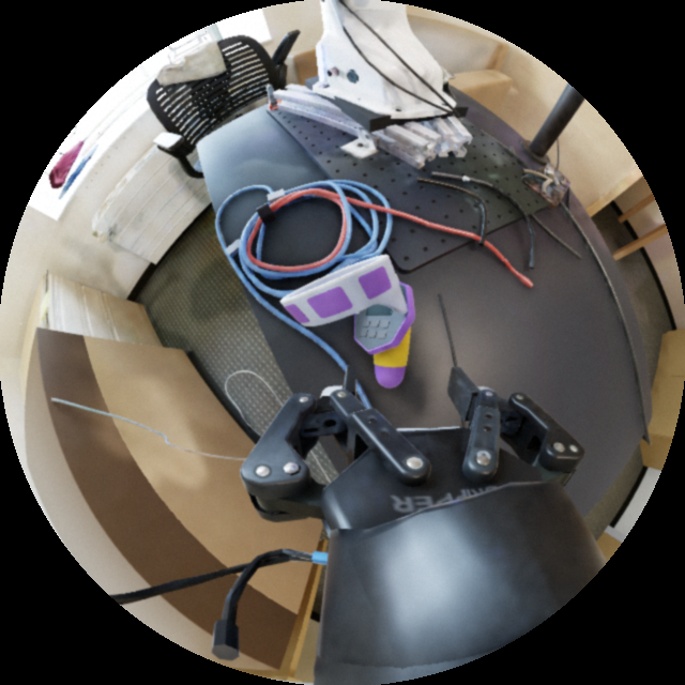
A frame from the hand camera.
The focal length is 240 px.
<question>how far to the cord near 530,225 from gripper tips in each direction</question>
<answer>186mm to the right, 150mm up and 108mm forward</answer>
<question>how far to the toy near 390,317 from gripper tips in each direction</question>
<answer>8mm to the left, 34mm up and 36mm forward</answer>
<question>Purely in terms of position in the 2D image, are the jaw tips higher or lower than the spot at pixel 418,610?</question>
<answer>higher</answer>
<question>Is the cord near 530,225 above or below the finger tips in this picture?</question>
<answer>above</answer>
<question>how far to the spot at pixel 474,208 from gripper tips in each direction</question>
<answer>110mm to the right, 161mm up and 129mm forward</answer>
